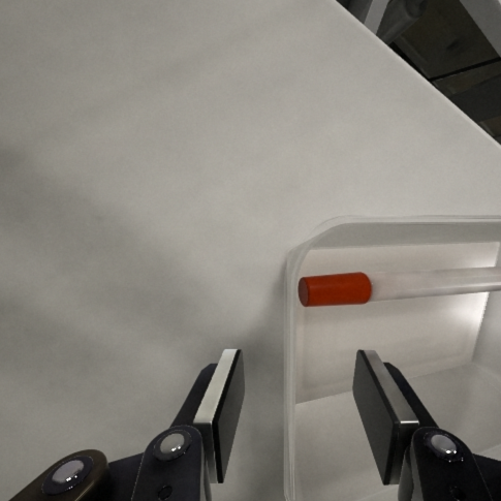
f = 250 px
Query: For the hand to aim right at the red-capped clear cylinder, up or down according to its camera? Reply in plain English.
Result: The answer is up.
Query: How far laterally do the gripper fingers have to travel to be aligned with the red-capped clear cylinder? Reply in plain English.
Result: Probably 7.5 centimetres right.
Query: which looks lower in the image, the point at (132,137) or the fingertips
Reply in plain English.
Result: In the image, the fingertips appear lower than the point at (132,137).
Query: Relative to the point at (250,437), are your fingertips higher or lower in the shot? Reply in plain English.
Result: The fingertips are higher in the shot.
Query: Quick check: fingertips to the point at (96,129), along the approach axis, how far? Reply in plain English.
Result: The point at (96,129): 0.7 centimetres.
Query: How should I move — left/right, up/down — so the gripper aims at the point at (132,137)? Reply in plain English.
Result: 5.9 centimetres left and 8.5 centimetres up to line up with the point at (132,137).
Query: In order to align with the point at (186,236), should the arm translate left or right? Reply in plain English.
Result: From what I can see, left.
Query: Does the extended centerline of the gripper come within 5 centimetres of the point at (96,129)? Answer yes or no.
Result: No
